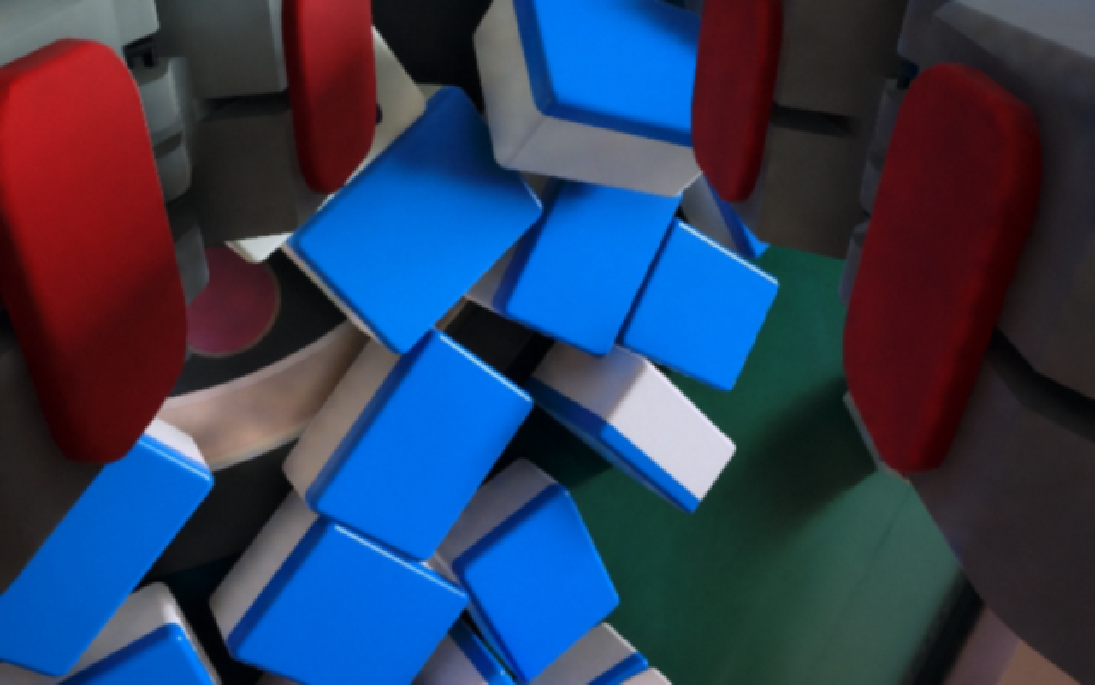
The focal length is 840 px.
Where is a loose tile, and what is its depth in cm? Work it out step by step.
Location: (705, 334)
Opposite edges: (670, 369), (727, 250)
Apparent size = √((727 - 670)² + (369 - 250)²) = 132 px
True size ≈ 3.4 cm
Depth = focal length × true size / apparent size = 840 × 3.4 / 132 = 21.6 cm
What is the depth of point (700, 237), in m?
0.208
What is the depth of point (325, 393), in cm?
19.2
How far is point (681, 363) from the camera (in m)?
0.217
